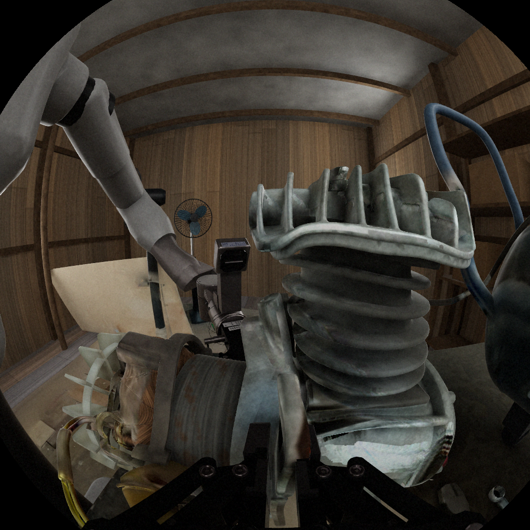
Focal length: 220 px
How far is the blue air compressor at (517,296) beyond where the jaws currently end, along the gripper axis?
Around 38 millimeters
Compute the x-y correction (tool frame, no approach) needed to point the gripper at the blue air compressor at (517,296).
210 millimeters to the right, then 47 millimeters up
